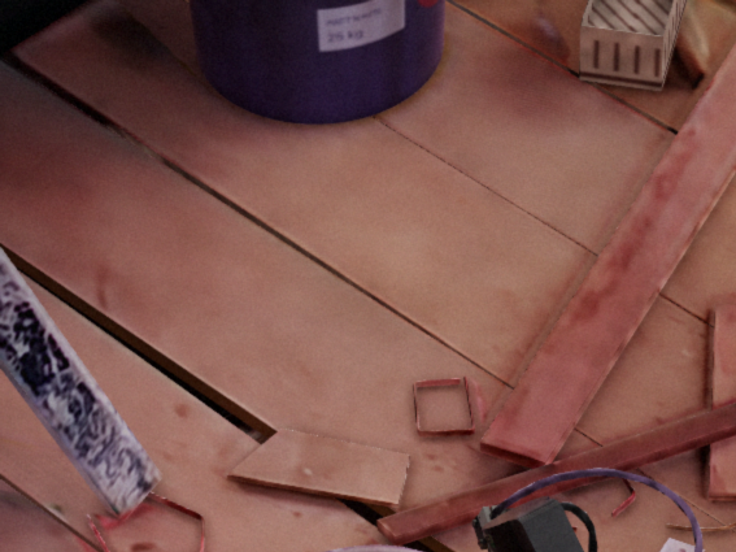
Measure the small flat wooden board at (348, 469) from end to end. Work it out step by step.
Actual size ≈ 15.0 cm
Edges: (252, 453), (404, 479)
Size in the image = √((404 - 252)² + (479 - 453)²) = 154 px
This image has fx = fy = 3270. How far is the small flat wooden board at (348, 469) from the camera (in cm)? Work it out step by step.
Distance from the camera = focal length · actual size / size in the image = 3270 · 15.0 / 154 = 318.5 cm
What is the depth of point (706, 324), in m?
3.259
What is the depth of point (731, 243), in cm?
333.7
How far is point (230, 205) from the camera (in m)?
3.389
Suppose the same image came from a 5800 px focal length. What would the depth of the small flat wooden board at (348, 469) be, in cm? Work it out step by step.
Distance from the camera = focal length · actual size / size in the image = 5800 · 15.0 / 154 = 564.9 cm
